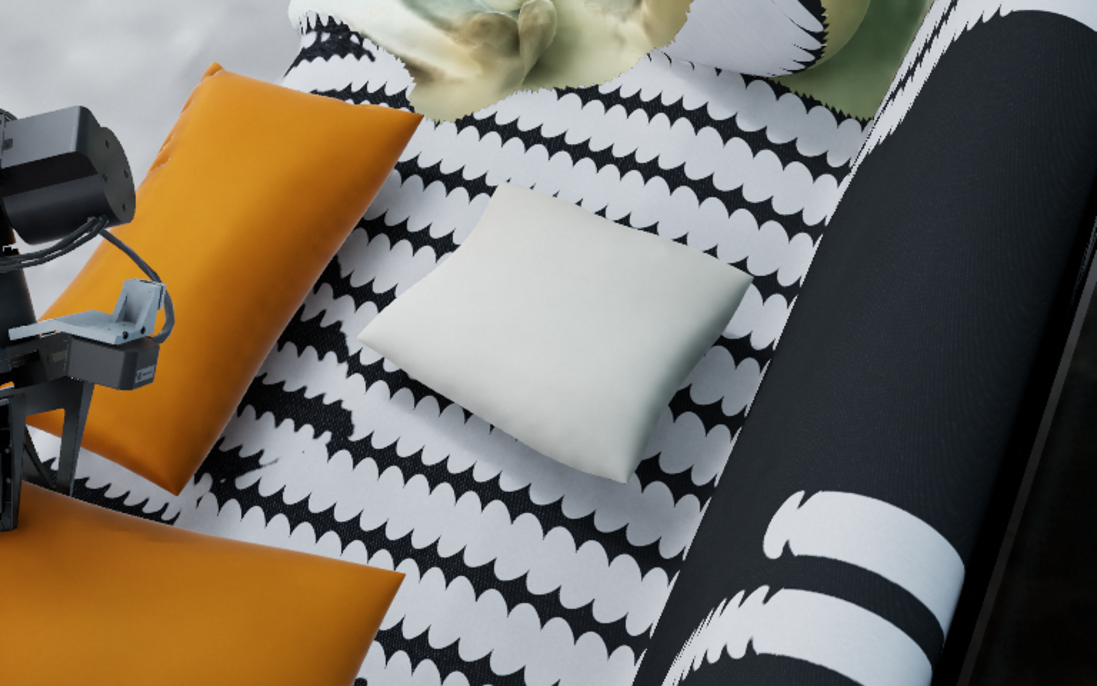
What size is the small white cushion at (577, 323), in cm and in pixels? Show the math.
Actual span ≈ 20.7 cm
Edges: (454, 251), (681, 385)
Span in pixels = √((681 − 454)² + (385 − 251)²) = 264 px
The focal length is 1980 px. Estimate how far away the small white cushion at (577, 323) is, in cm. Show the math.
Distance = focal length × actual span ÷ span in pixels = 1980 × 20.7 ÷ 264 = 155.2 cm
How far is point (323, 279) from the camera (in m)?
1.587
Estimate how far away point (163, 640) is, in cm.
105.8
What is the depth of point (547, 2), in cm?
170.1
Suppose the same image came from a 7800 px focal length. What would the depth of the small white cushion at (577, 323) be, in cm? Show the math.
Distance = focal length × actual span ÷ span in pixels = 7800 × 20.7 ÷ 264 = 611.6 cm
